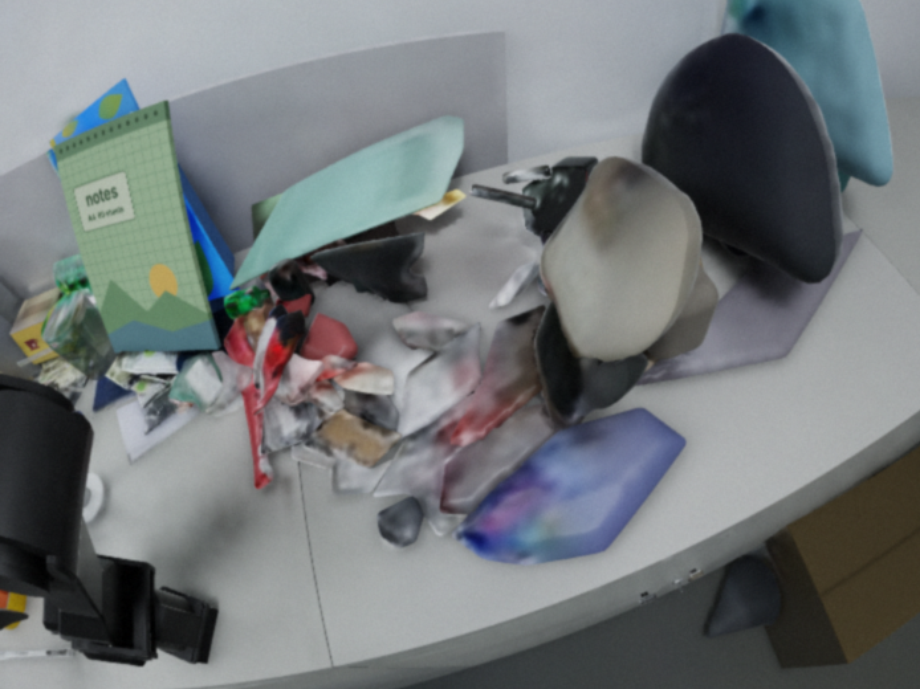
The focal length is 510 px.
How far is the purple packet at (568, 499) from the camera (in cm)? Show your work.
True size ≈ 18.8 cm
Opposite edges: (505, 562), (654, 414)
Size in pixels = sqrt((654 - 505)^2 + (562 - 414)^2) = 210 px
Distance = focal length * true size / size in pixels = 510 * 18.8 / 210 = 45.7 cm
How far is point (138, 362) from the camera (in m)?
0.555
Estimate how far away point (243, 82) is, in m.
0.547
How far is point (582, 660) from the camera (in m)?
1.032
